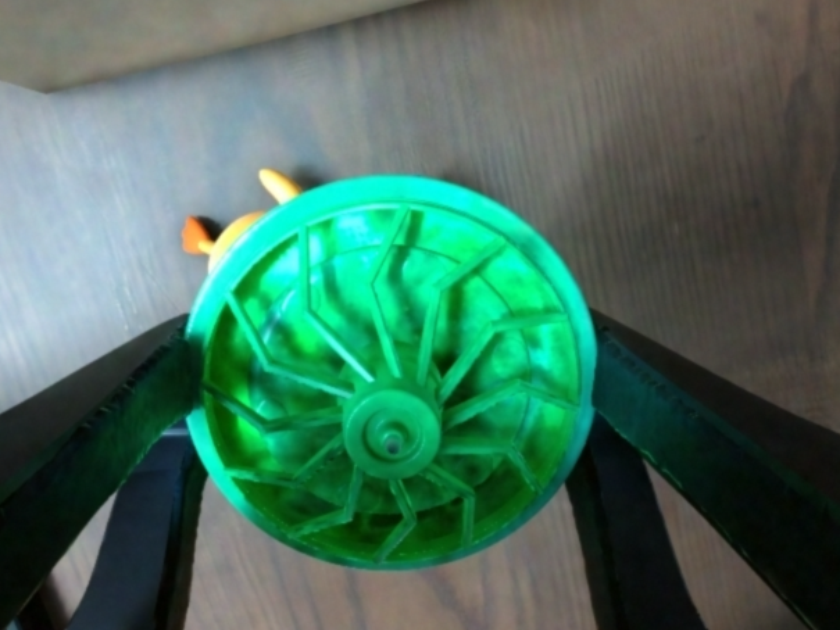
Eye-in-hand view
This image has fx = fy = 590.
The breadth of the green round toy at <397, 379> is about five centimetres.
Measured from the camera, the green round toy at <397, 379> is six centimetres away.
